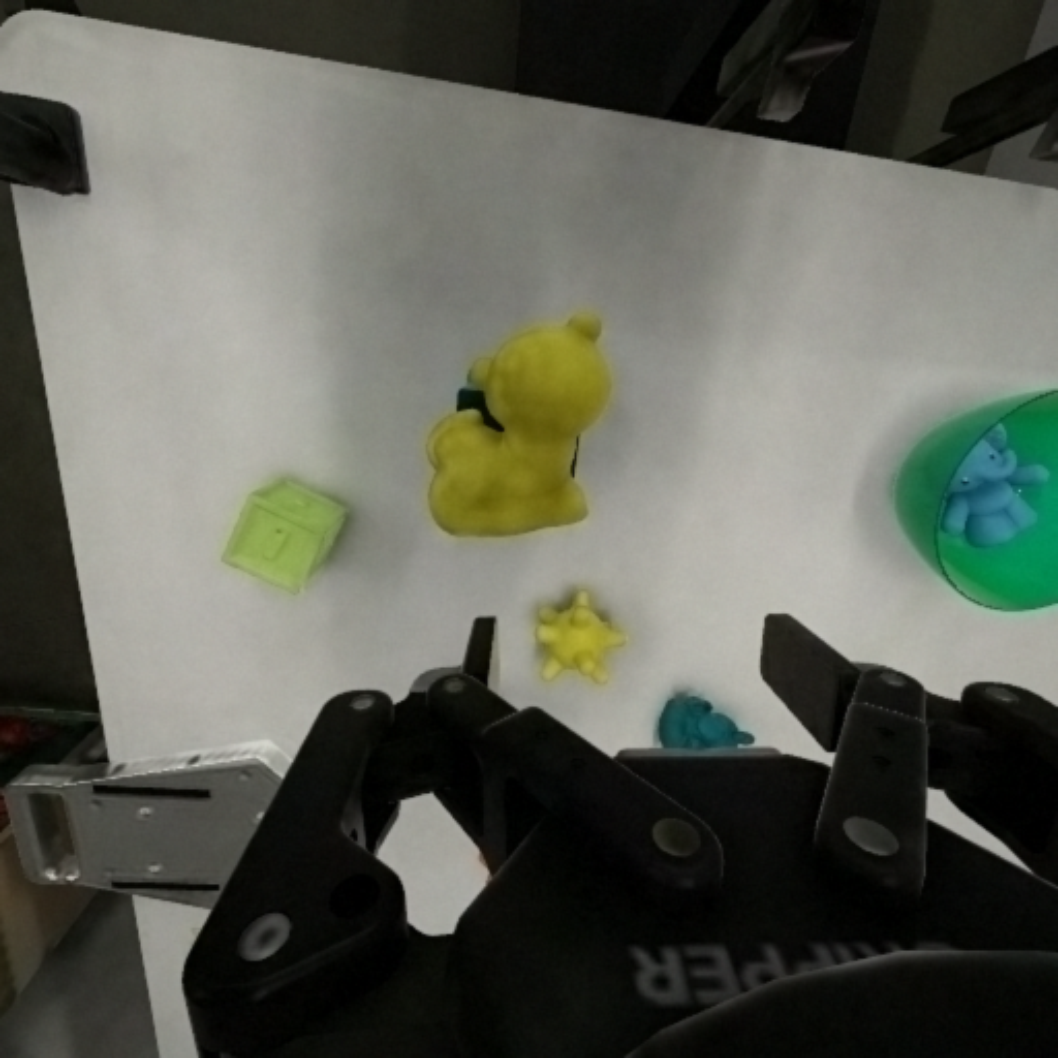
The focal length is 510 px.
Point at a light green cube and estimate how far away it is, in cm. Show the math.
Position in the image: (294, 534)
Edges: (262, 578), (305, 487)
Size in pixels = sqrt((305 - 262)**2 + (578 - 487)**2) = 101 px
Physical size ~ 7.3 cm
Distance = focal length * physical size / size in pixels = 510 * 7.3 / 101 = 36.9 cm
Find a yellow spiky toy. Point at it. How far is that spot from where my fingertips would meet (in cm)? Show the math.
Where the fingertips would meet: at (623, 626), depth ~ 16.8 cm
Yellow spiky toy: at (579, 649), depth ~ 37.8 cm
Ahead = object depth - fingertip depth = 37.8 - 16.8 = 21.0 cm
Right of the fingertips ~ 0.6 cm
Down from the fingertips ~ 5.8 cm
Distance = sqrt(ahead**2 + right**2 + down**2) = sqrt(21.0**2 + 0.6**2 + 5.8**2) = 21.8 cm
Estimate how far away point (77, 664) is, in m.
1.235
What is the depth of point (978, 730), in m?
0.103
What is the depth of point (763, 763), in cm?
8.9
